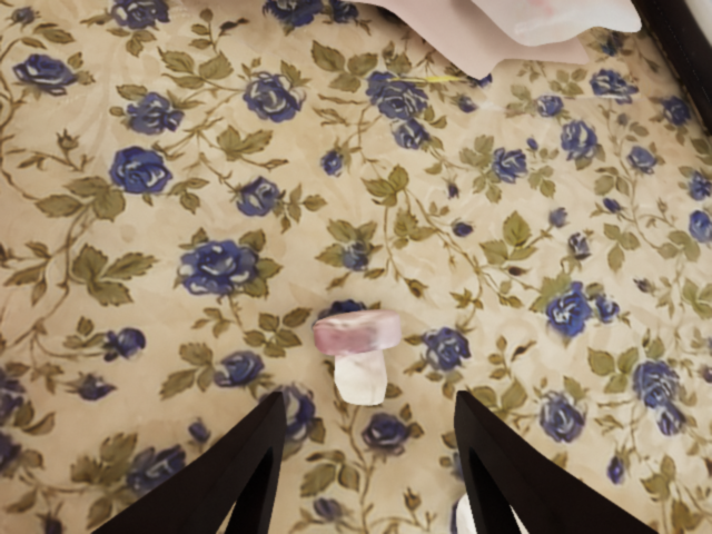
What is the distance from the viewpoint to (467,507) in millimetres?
138

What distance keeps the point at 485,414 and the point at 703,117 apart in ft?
0.86

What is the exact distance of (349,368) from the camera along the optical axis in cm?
12.2

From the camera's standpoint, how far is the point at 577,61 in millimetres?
193

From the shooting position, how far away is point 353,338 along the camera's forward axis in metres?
0.11

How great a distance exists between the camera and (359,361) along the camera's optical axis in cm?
12.1

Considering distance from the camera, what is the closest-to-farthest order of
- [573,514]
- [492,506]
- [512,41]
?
[573,514] → [492,506] → [512,41]

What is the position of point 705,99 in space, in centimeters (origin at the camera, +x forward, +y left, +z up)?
(20.4, -21.7, 10.4)

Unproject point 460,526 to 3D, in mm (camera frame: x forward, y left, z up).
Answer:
(142, -45, -112)

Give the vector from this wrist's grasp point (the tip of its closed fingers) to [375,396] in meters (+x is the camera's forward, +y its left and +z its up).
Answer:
(0.019, -0.003, -0.004)

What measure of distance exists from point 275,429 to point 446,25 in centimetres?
19.7

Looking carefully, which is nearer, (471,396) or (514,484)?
(514,484)

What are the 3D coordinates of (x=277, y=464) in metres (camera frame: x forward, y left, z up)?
(0.094, 0.022, -0.056)

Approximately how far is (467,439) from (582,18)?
0.20 metres

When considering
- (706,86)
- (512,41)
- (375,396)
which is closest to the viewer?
(375,396)

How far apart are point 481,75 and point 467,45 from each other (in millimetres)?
16

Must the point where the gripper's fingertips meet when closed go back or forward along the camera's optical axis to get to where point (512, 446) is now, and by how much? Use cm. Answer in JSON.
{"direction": "back", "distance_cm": 3.4}

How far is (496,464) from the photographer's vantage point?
0.230 feet

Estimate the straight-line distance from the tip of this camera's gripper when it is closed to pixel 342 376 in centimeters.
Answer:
2.3

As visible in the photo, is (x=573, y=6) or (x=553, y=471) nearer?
(x=553, y=471)

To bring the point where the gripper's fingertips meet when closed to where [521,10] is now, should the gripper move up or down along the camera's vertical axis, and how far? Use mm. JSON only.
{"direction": "up", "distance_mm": 168}

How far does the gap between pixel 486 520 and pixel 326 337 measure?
68 millimetres

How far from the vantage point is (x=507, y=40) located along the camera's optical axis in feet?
0.59

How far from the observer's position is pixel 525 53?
184mm

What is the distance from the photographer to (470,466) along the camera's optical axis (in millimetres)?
87

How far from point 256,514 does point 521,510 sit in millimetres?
61

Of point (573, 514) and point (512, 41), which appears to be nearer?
point (573, 514)
